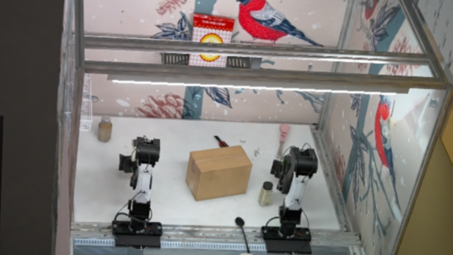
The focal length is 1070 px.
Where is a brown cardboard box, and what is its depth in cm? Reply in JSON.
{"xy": [203, 182], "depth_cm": 440.6}
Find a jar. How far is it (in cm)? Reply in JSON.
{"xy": [105, 133], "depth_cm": 468.1}
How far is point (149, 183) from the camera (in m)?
4.116
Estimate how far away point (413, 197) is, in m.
3.835
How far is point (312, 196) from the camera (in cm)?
457.7
